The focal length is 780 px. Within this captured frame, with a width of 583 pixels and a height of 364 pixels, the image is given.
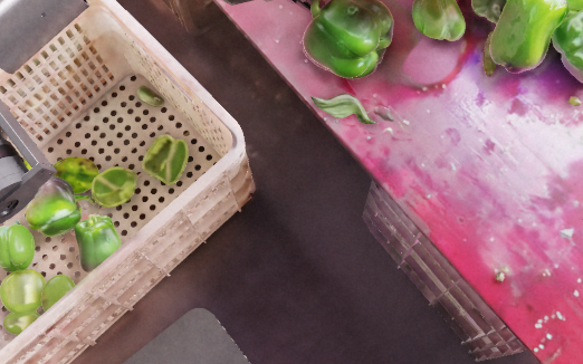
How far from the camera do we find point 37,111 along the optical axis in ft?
4.207

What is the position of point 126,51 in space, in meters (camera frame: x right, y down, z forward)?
(-0.277, -0.219, 1.299)

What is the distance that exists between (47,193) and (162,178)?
7.51 inches

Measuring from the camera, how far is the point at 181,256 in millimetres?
1287

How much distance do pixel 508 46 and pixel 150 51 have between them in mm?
500

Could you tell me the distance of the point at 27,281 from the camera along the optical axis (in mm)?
1275

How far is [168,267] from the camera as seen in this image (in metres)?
1.282

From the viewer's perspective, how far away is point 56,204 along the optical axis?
1.266m

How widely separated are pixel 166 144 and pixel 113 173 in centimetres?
10.5

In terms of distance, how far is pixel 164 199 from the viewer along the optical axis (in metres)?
1.331

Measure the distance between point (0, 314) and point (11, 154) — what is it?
2.152 ft

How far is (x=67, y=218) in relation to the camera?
1.280m

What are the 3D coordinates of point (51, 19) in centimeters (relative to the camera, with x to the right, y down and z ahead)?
(-22.8, -15.4, 73.1)

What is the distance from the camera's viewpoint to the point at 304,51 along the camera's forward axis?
1.004 metres

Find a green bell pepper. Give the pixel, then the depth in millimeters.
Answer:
(341, 49), 938 millimeters

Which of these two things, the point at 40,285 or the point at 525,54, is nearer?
the point at 525,54

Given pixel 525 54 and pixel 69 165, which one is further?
pixel 69 165

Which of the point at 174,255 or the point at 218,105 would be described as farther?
the point at 174,255
